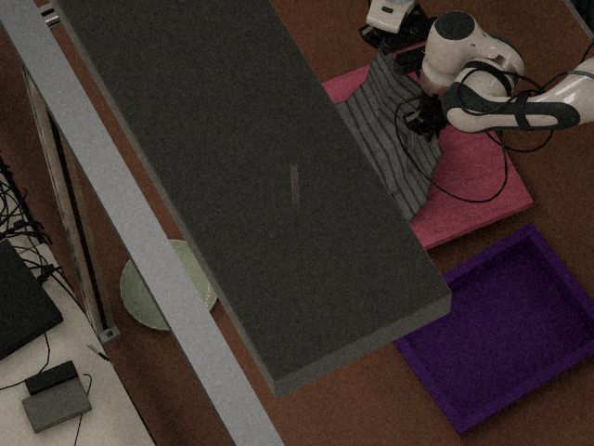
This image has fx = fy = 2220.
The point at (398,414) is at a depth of 4.28 meters.
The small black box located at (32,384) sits 4.30 meters from the camera.
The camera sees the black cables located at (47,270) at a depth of 4.40 meters.
